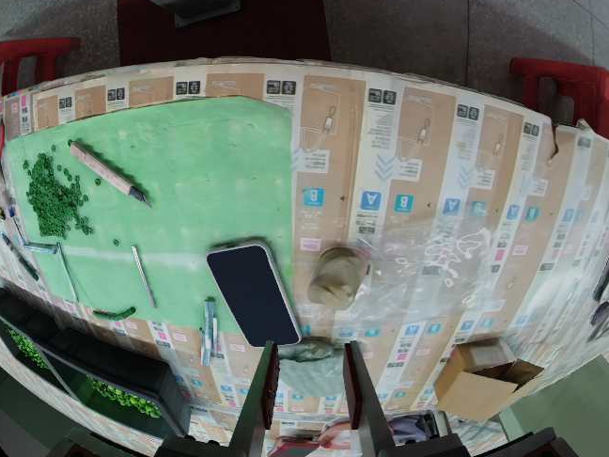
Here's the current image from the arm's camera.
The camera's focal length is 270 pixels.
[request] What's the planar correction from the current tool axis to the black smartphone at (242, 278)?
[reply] The gripper should go 7.9 centimeters left and 2.3 centimeters down.
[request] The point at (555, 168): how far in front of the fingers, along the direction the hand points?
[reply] That'd be 14.3 centimeters.
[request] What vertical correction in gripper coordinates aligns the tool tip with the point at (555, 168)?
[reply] In the end effector's frame, the vertical correction needed to align with the point at (555, 168) is 11.3 centimeters up.
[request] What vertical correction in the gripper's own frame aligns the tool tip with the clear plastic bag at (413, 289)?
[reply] It's 4.5 centimeters down.
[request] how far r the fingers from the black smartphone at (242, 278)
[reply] Approximately 18.8 centimeters.
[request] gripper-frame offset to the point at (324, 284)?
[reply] In the end effector's frame, the offset from the fingertips to the point at (324, 284) is 1.3 centimeters right, 1.2 centimeters down and 13.3 centimeters forward.
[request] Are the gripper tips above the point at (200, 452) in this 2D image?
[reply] Yes.
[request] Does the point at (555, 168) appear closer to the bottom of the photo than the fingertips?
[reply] No.
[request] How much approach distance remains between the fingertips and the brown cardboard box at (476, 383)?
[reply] That'd be 15.2 centimeters.
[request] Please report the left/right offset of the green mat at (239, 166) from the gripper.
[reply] From here, 7.2 centimeters left.
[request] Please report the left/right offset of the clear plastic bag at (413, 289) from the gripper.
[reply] 12.7 centimeters right, roughly.
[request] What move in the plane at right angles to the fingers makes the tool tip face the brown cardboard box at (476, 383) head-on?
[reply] Move 25.6 centimeters right and 21.4 centimeters down.
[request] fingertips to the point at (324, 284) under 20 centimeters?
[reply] yes
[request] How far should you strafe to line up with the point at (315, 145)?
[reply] Roughly 0.4 centimeters right for the point at (315, 145).
